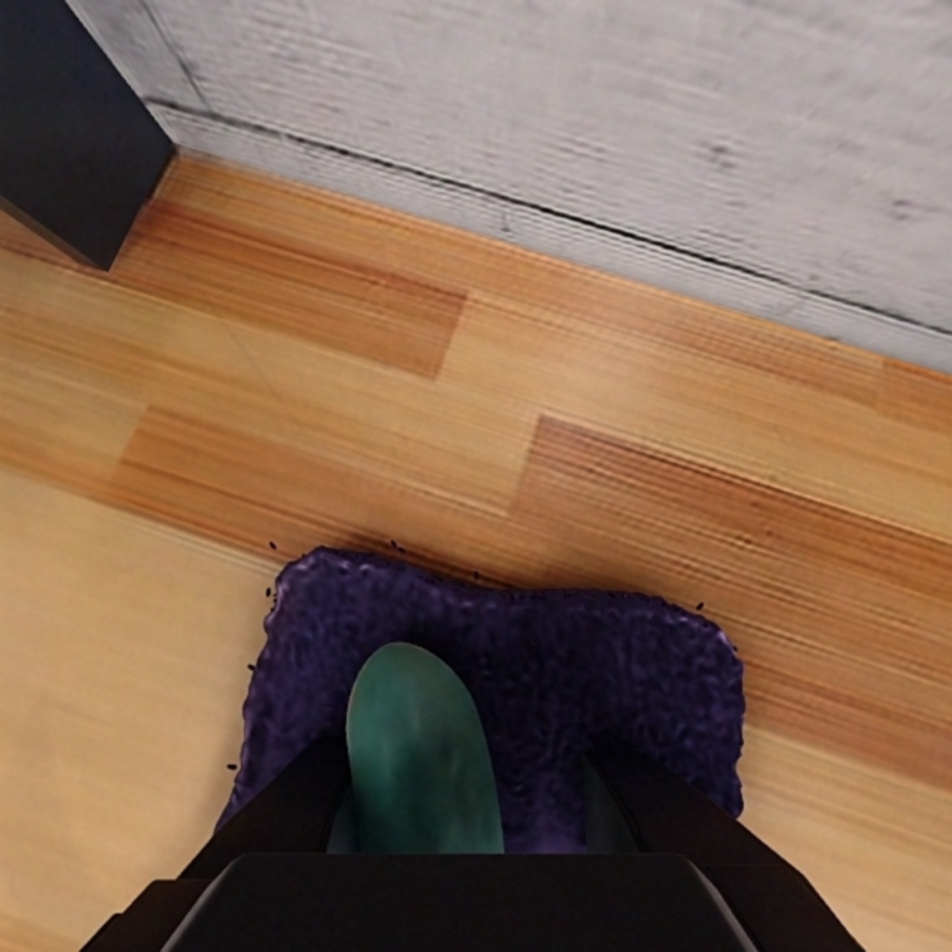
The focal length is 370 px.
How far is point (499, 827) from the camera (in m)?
0.063
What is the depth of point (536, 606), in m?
0.081
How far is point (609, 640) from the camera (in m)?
0.079
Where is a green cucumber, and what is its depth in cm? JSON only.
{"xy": [400, 805], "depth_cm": 5.4}
